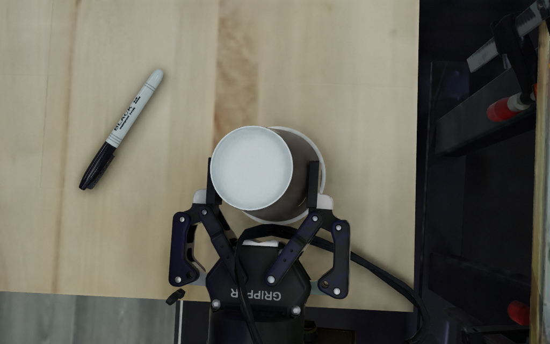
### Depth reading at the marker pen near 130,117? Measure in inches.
About 21.0 inches

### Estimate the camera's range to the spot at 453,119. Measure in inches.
About 41.8 inches

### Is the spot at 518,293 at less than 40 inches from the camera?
Yes

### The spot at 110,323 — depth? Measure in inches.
About 55.3 inches

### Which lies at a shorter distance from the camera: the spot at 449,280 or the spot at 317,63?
The spot at 317,63

